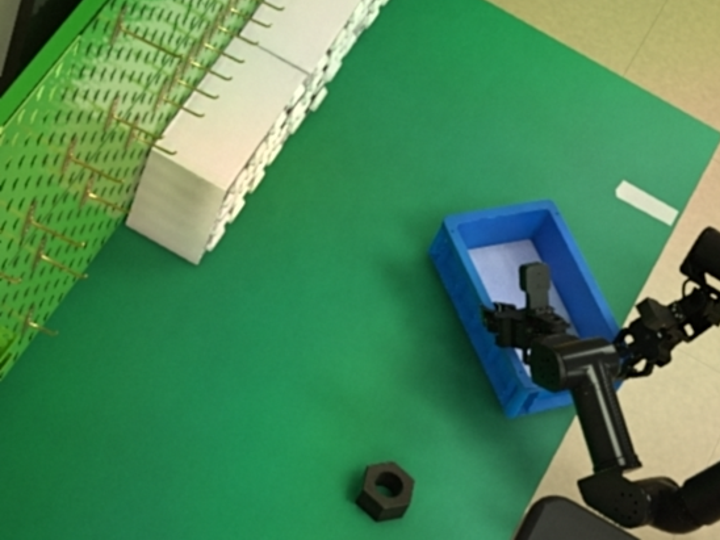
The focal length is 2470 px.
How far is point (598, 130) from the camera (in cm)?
487.9
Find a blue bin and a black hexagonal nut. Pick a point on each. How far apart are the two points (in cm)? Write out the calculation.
Blue bin: at (456, 227), depth ≈ 447.2 cm
Black hexagonal nut: at (385, 507), depth ≈ 414.6 cm
Offset in the image plane ≈ 48.5 cm
Depth offset = 447.2 − 414.6 = 32.6 cm
Distance = √(offset in the image plane² + depth offset²) = √(48.5² + 32.6²) = 58.4 cm
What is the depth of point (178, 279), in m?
4.36
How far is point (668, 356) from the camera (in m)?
4.36
